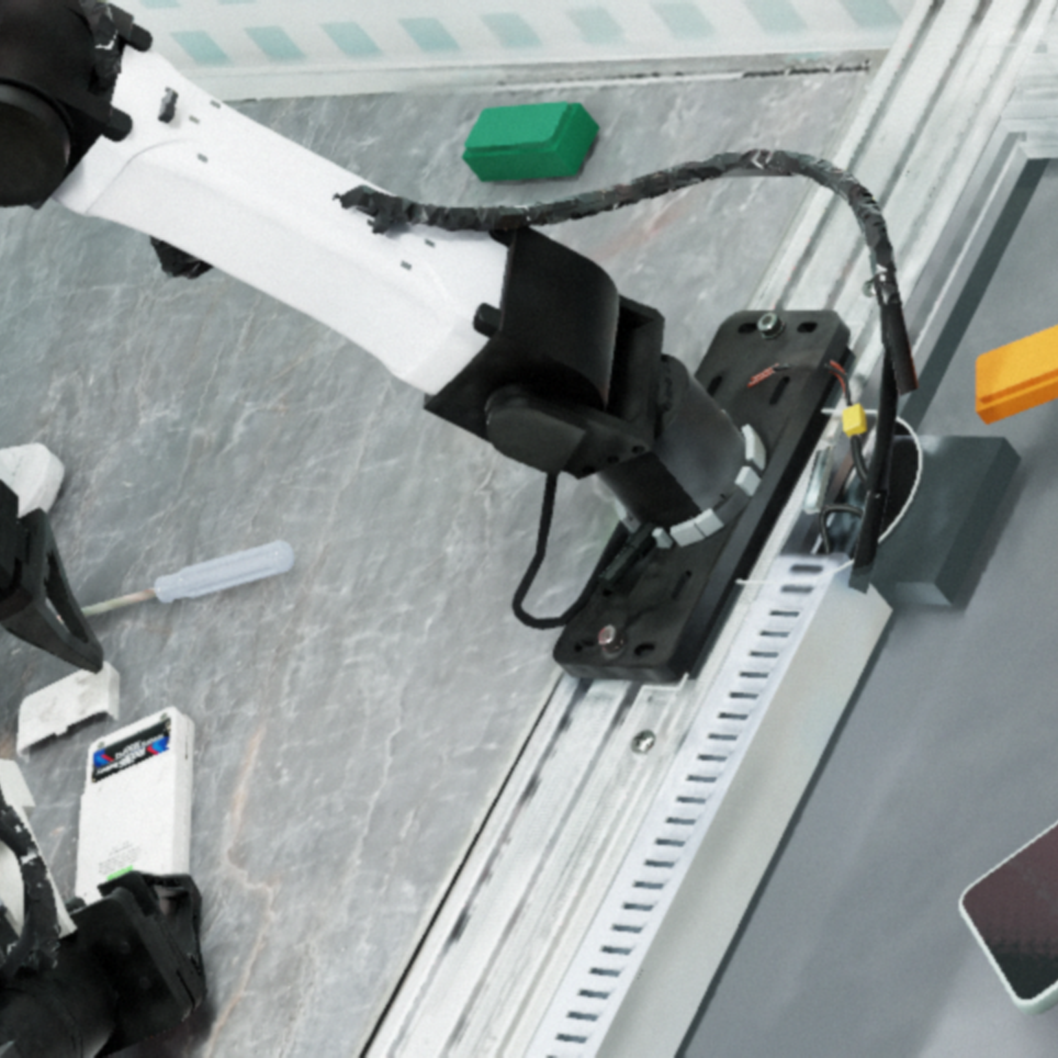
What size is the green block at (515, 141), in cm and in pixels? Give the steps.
Actual size ≈ 6.8 cm
Opposite edges: (464, 145), (594, 136)
Apparent size = √((594 − 464)² + (145 − 136)²) = 130 px
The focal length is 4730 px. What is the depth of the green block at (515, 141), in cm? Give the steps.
Distance = focal length × actual size ÷ apparent size = 4730 × 6.8 ÷ 130 = 247.4 cm
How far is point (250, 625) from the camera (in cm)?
228.3
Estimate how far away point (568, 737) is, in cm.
210.5
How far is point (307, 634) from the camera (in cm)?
225.4
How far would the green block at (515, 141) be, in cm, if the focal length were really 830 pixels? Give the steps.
Distance = focal length × actual size ÷ apparent size = 830 × 6.8 ÷ 130 = 43.4 cm
